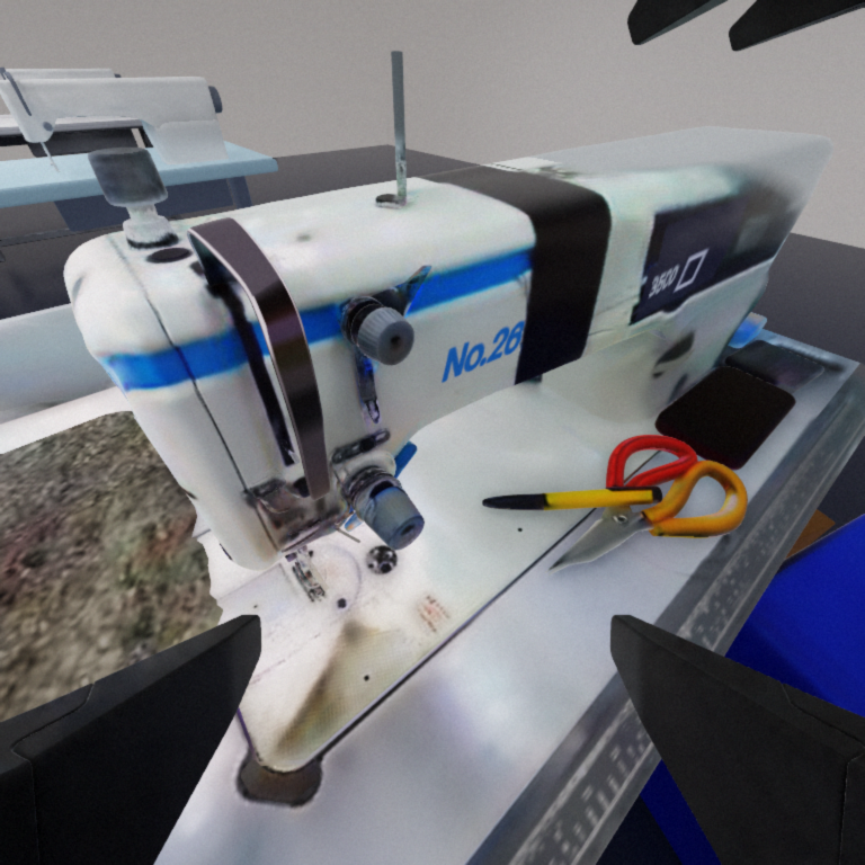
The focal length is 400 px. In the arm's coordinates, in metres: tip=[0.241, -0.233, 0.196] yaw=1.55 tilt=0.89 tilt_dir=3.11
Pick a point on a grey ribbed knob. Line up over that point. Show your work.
Grey ribbed knob: pixel (398, 337)
Where the gripper would land: (432, 754)
Error right in the picture ≈ -0.011 m
Error up in the picture ≈ 0.073 m
Picture right, in the arm's axes = (cos(yaw), sin(yaw)) = (cos(1.55), sin(1.55)) = (0.021, 1.000)
Picture up, in the arm's axes = (-sin(yaw), cos(yaw)) = (-1.000, 0.021)
Move = error right × picture right + error up × picture up = -0.011 × (0.021, 1.000) + 0.073 × (-1.000, 0.021) = (-0.073, -0.009) m
New position = tip + move = (0.241, -0.233) + (-0.073, -0.009) = (0.168, -0.242) m
Distance to move = √((-0.073)² + (-0.009)²) = 0.074 m
Lined up already (within 0.02 m)? 0.074 ≥ 0.02, so no
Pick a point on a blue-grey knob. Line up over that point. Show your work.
Blue-grey knob: pixel (393, 524)
Where the gripper would land: (432, 754)
Error right in the picture ≈ -0.016 m
Error up in the picture ≈ 0.057 m
Picture right, in the arm's axes = (cos(yaw), sin(yaw)) = (cos(1.55), sin(1.55)) = (0.021, 1.000)
Picture up, in the arm's axes = (-sin(yaw), cos(yaw)) = (-1.000, 0.021)
Move = error right × picture right + error up × picture up = -0.016 × (0.021, 1.000) + 0.057 × (-1.000, 0.021) = (-0.057, -0.015) m
New position = tip + move = (0.241, -0.233) + (-0.057, -0.015) = (0.184, -0.248) m
Distance to move = √((-0.057)² + (-0.015)²) = 0.059 m
Lined up already (within 0.02 m)? 0.059 ≥ 0.02, so no
